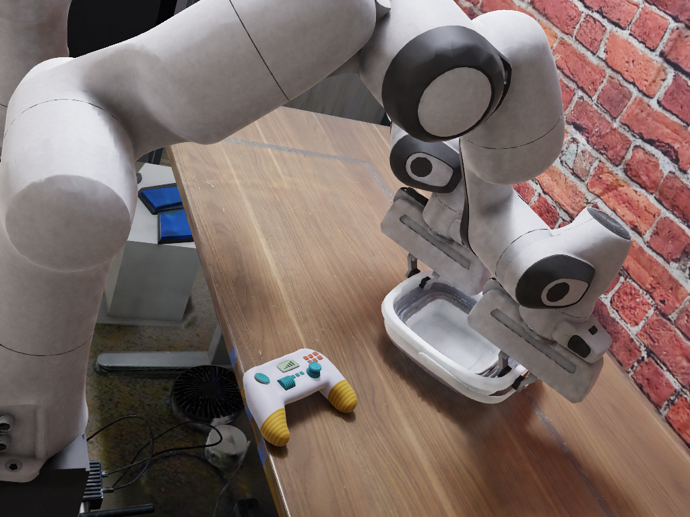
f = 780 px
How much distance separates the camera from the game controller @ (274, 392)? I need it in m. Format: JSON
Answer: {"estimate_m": 0.99}
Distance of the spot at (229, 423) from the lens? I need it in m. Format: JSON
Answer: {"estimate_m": 2.11}
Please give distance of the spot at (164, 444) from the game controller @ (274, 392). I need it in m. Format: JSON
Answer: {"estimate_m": 1.16}
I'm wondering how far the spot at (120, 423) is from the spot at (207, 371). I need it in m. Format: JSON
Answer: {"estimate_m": 0.28}
